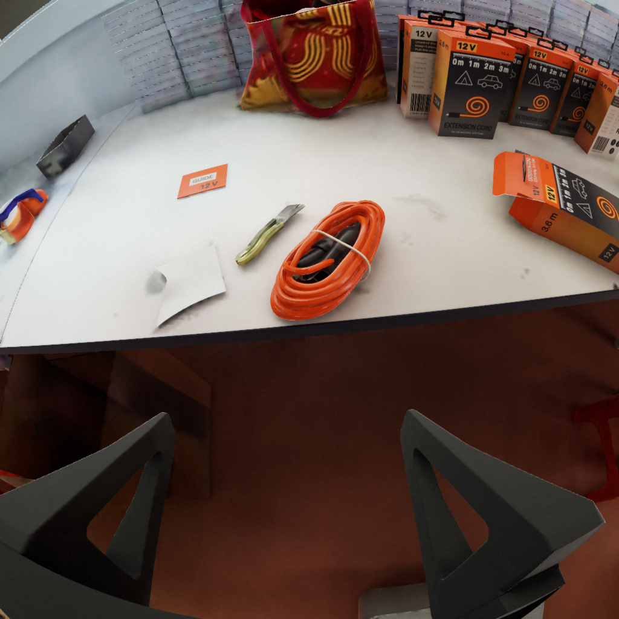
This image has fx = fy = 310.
<question>Please work out how wide the orange coiled cord at (311, 300) is. (Unit: inches) Tell me briefly.</question>
<answer>Close to 2.6 in.</answer>
<question>Is the extension cord box at (541, 85) nearer the camera than the orange coiled cord at (311, 300), or is it the reverse? Answer in a sentence.</question>
<answer>The orange coiled cord is closer.</answer>
<question>Along the viewing direction, how far away is the white sheet at (181, 278) in inches? Tell me briefly.</question>
<answer>Estimated at 12.8 in.</answer>
